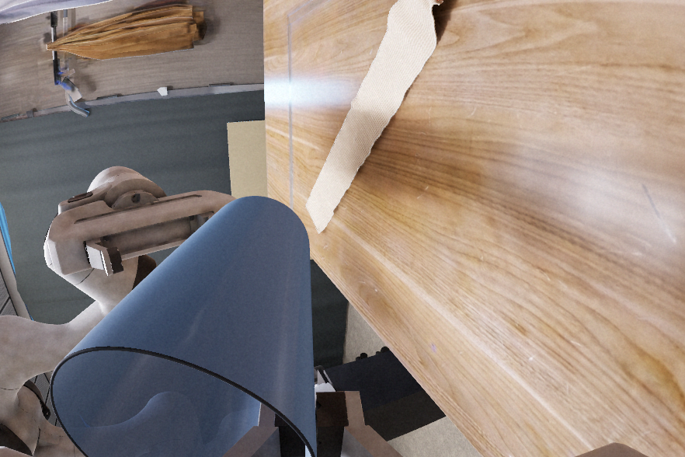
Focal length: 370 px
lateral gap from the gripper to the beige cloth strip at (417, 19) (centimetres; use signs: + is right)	+10.7
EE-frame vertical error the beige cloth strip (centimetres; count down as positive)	-18.1
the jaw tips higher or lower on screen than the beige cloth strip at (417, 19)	lower
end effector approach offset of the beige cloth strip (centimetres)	26.6
